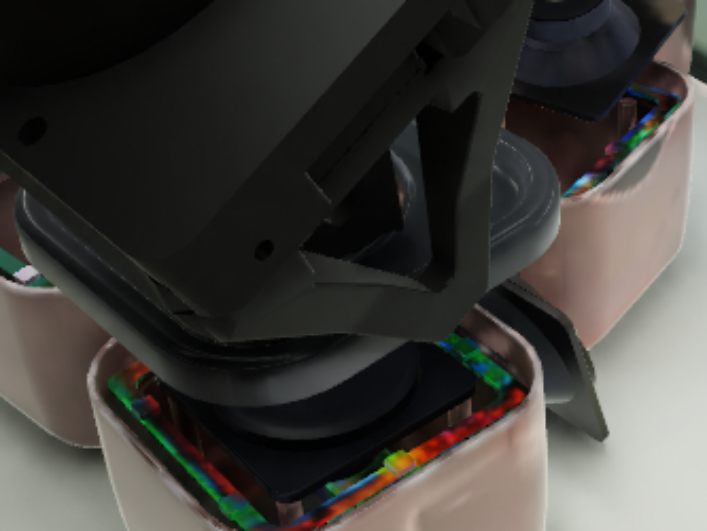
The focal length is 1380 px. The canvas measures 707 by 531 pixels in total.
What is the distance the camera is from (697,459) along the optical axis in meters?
0.347

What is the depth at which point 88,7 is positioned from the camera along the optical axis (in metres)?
0.155

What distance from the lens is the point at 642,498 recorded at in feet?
1.110

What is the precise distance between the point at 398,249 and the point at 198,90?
0.355 feet

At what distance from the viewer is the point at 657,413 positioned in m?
0.362

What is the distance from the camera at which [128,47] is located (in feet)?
0.528

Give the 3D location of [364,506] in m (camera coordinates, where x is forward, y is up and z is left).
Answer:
(0.268, -0.047, -0.002)

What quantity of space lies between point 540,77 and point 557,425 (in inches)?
3.92

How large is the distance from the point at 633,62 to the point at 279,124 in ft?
0.853

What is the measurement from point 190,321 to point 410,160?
4.40 inches

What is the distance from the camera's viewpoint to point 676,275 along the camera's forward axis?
0.408m

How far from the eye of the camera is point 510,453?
0.289 metres

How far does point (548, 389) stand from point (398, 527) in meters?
0.079

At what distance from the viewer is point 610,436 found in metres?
0.357

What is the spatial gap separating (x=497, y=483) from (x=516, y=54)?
0.391 feet

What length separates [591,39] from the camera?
387mm

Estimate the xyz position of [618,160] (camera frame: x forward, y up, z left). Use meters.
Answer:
(0.368, 0.028, -0.071)

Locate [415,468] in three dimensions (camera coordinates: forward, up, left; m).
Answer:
(0.283, -0.042, -0.013)
